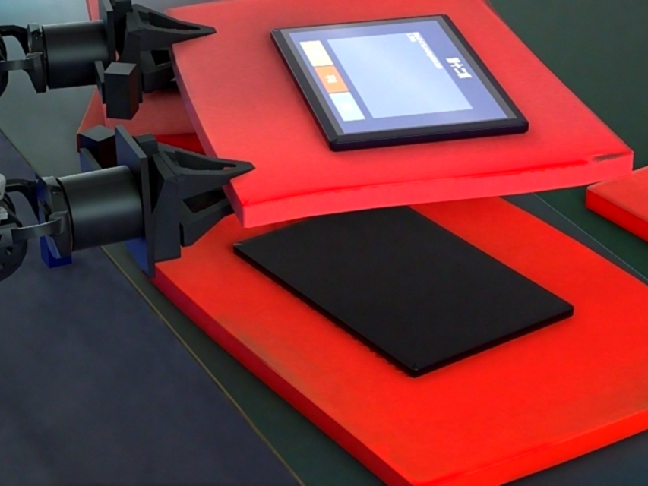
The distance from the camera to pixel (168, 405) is 3.01 m.
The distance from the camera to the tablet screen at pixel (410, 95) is 1.67 m.
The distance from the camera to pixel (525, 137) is 1.62 m.
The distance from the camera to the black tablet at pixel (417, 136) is 1.61 m.
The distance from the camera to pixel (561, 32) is 2.19 m.
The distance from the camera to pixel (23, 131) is 1.96 m.
